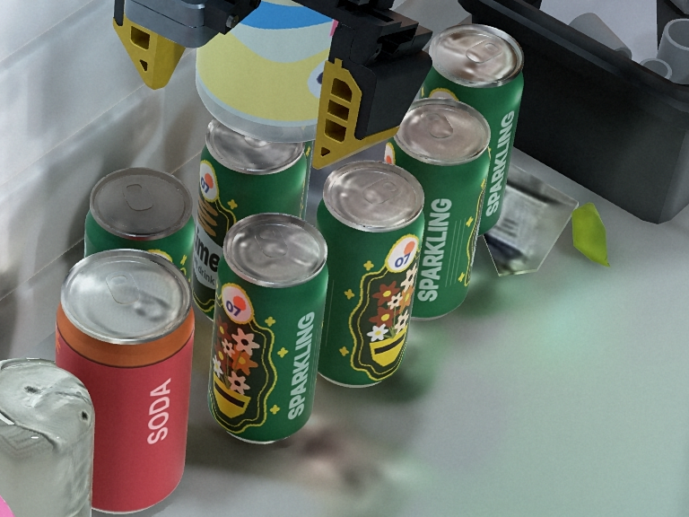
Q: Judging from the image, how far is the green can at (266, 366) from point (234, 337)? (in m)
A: 0.02
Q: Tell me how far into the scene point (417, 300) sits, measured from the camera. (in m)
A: 1.48
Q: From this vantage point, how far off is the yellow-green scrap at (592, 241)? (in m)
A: 1.54
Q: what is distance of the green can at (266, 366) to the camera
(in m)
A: 1.37
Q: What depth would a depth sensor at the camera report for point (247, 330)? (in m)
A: 1.36
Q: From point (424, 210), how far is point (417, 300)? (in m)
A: 0.07
